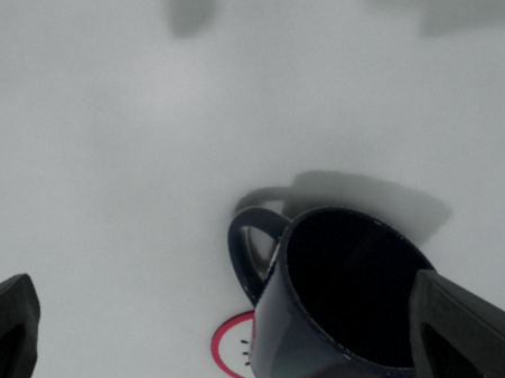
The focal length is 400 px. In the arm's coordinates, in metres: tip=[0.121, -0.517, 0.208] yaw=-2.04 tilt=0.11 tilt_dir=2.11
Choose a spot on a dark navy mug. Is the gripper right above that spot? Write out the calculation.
Dark navy mug: pixel (305, 339)
Going straight down, the gripper lands at: (233, 109)
Error right in the picture ≈ 0.032 m
Error up in the picture ≈ -0.071 m
Picture right, in the arm's axes = (cos(yaw), sin(yaw)) = (cos(-2.04), sin(-2.04)) = (-0.452, -0.892)
Picture up, in the arm's axes = (-sin(yaw), cos(yaw)) = (0.892, -0.452)
Move = error right · picture right + error up · picture up = 0.032 · (-0.452, -0.892) + (-0.071) · (0.892, -0.452) = (-0.078, 0.004) m
New position = tip + move = (0.121, -0.517) + (-0.078, 0.004) = (0.043, -0.513) m
Length of the move = √((-0.078)² + 0.004²) = 0.078 m
Lined up (within 0.02 m)? 0.078 ≥ 0.02, so no
